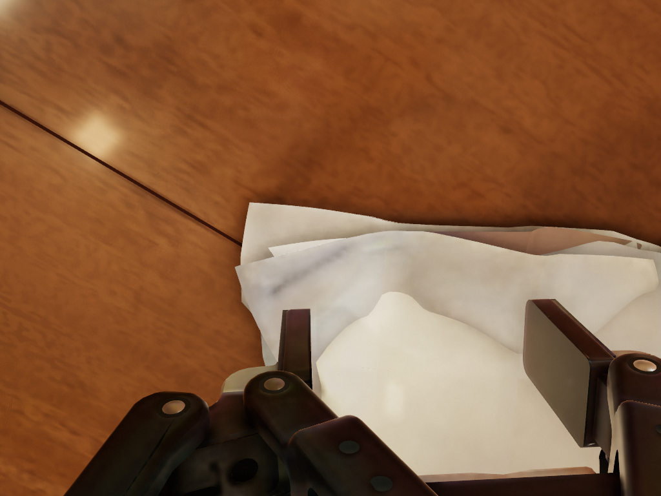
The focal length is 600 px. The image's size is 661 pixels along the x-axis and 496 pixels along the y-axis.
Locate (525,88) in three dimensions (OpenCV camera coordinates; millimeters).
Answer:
(63, -51, 192)

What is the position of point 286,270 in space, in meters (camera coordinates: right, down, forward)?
(-0.014, 0.007, 0.190)

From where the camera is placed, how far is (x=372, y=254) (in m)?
0.193

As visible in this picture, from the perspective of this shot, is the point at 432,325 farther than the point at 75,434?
No

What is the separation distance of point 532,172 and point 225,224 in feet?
0.340

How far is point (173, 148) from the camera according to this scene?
193 millimetres

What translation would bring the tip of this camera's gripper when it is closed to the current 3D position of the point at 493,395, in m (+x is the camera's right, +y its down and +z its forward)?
(0.030, 0.025, 0.029)

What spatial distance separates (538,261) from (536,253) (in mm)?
19

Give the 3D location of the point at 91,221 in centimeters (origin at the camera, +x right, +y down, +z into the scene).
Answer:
(-7.9, -0.9, 19.8)

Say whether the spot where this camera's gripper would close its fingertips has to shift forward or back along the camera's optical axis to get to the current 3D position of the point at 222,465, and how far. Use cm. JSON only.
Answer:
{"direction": "back", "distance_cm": 5.8}

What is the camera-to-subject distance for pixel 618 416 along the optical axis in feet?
0.322

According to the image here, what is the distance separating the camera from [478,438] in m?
0.197

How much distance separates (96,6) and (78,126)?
37mm

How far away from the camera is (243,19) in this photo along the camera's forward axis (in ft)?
0.601

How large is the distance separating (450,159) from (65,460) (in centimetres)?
17.6

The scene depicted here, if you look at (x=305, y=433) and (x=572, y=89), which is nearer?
(x=305, y=433)

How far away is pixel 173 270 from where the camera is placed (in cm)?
20.4

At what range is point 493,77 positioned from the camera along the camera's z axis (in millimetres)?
191

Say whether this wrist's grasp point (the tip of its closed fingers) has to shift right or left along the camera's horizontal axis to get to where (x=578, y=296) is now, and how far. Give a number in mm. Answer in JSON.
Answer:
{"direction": "right", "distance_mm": 55}

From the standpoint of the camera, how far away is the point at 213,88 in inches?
7.41

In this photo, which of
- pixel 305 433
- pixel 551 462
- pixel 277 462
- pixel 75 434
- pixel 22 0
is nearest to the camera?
pixel 305 433

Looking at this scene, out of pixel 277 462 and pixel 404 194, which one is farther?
pixel 404 194

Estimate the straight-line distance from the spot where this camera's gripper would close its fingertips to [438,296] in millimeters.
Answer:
30

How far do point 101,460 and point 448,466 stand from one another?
0.132 m

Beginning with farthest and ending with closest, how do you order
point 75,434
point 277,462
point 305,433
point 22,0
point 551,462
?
1. point 75,434
2. point 551,462
3. point 22,0
4. point 277,462
5. point 305,433

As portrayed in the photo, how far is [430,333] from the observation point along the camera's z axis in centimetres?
19.6

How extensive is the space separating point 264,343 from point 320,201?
0.053 meters
